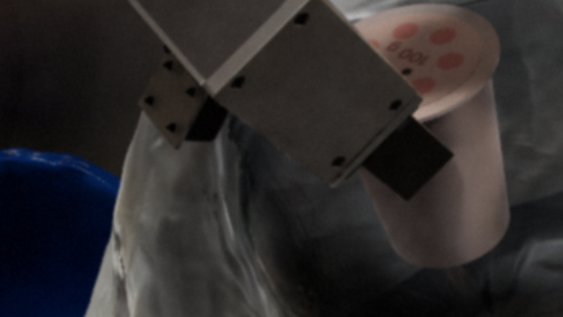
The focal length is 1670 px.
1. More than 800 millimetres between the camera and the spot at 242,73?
no
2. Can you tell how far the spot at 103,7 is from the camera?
roughly 862 millimetres
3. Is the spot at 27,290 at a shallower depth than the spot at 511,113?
no
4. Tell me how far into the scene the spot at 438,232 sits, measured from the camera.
roughly 685 millimetres
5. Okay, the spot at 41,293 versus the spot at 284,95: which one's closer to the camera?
the spot at 284,95
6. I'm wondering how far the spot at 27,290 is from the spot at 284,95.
roughly 566 millimetres
